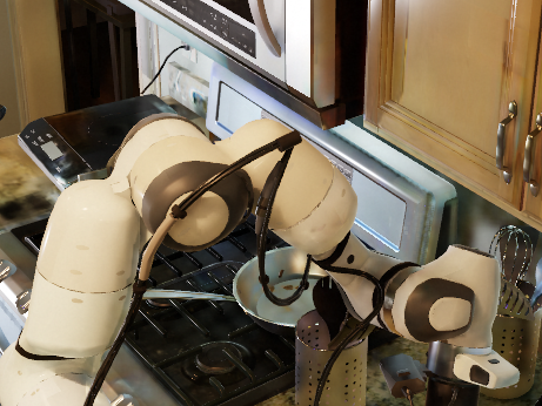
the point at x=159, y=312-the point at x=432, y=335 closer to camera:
The point at x=432, y=335
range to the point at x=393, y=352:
2.1 metres
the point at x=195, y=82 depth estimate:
2.9 metres
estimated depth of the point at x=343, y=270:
1.5 metres
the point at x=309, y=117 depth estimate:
1.8 metres
